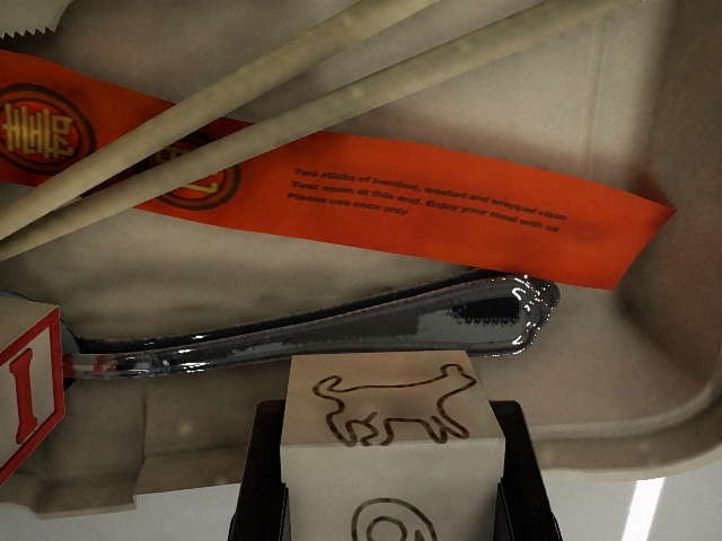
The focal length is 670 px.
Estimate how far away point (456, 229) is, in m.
0.142
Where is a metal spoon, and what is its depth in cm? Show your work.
Pixel: (502, 313)
Edges: (62, 371), (550, 310)
Size in pixels = √((550 − 62)² + (371 − 310)²) = 492 px
True size ≈ 11.2 cm
Depth = focal length × true size / size in pixels = 670 × 11.2 / 492 = 15.3 cm
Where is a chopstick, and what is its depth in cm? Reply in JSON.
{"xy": [313, 40], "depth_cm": 9.9}
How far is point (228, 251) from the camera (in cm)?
15.3
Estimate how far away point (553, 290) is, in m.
0.155
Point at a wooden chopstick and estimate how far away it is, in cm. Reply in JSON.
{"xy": [422, 69], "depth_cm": 10.0}
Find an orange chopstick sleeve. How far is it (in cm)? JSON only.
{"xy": [608, 236], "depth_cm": 14.3}
